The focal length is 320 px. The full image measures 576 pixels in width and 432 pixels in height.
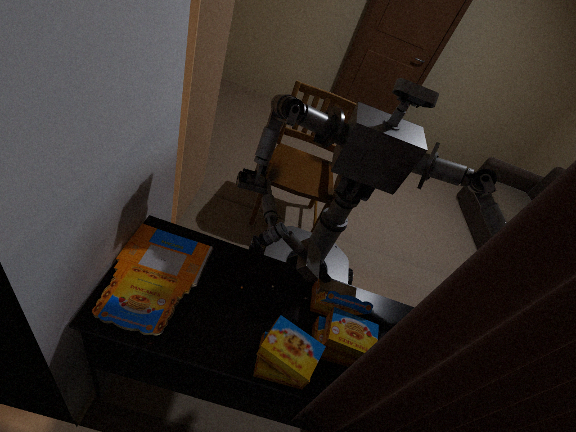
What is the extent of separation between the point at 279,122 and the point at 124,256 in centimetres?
74.4

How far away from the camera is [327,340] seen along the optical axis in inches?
40.05

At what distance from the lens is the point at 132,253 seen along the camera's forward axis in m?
1.138

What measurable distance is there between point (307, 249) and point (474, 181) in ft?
2.173

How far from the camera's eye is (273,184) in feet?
6.858

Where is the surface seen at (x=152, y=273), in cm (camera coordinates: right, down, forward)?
(-46.9, 20.0, 111.2)

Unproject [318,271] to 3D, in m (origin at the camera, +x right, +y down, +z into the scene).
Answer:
(0.113, 0.204, 1.179)

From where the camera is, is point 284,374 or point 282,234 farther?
point 282,234

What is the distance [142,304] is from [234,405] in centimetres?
52.7

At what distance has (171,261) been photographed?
1168 mm

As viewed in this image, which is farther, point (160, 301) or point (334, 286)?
point (334, 286)

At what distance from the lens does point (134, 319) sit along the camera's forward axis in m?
0.982

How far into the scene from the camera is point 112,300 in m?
1.002

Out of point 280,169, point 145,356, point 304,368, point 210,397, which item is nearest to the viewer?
point 304,368

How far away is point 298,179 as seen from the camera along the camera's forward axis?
218.8 centimetres

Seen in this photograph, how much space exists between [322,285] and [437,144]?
72.9cm

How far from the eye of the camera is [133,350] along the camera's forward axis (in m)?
1.020

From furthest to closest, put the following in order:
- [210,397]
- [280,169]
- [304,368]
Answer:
1. [280,169]
2. [210,397]
3. [304,368]

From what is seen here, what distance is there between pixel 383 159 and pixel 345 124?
0.204 metres

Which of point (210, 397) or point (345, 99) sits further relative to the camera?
point (345, 99)

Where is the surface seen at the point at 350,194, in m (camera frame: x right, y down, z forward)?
(0.282, -0.095, 1.439)

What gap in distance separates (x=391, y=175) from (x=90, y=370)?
4.499ft

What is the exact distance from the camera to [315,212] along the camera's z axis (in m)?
2.476
